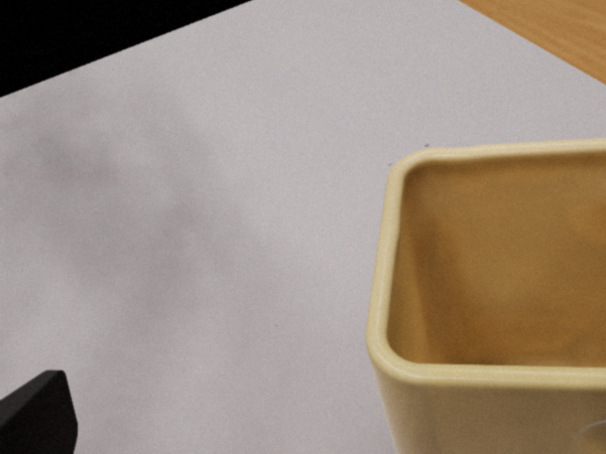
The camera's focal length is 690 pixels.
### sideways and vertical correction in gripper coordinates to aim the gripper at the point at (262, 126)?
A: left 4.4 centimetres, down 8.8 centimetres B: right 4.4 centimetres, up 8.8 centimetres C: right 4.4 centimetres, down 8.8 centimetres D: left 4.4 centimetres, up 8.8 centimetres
A

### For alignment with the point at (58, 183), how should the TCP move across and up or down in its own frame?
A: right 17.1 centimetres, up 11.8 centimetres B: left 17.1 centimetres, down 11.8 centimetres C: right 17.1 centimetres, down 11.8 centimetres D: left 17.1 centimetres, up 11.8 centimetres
B

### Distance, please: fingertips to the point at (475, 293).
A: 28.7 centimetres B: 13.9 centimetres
B

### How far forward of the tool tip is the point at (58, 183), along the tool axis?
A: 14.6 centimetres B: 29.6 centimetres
B

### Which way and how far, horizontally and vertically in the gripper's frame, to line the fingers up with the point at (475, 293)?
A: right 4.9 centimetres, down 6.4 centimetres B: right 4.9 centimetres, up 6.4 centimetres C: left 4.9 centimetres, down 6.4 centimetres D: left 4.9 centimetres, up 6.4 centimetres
A

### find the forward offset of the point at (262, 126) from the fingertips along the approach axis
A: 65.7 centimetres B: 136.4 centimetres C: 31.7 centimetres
C

